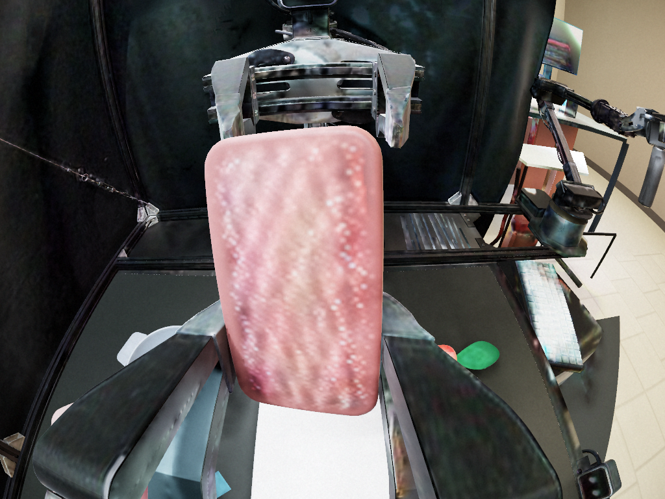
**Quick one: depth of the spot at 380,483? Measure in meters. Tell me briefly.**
0.236 m, roughly.

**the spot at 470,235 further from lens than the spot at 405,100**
Yes.

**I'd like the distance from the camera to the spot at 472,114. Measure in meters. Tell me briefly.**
Somewhere near 0.509 m.

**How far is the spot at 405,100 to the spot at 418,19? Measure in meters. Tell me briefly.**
It's about 0.460 m.

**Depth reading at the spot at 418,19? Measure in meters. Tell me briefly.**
It's about 0.401 m away.

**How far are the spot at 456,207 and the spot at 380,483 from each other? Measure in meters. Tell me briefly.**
It comes to 0.558 m.

